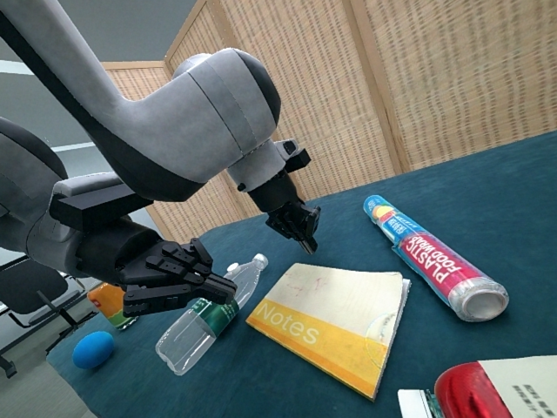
[INFO] nearer of the notebook at (x=370, y=306) and the blue ball at (x=97, y=342): the notebook
[INFO] the clear water bottle at (x=198, y=318) distance to camera: 30.9 centimetres
[INFO] width of the notebook at (x=370, y=306): 14.6 centimetres
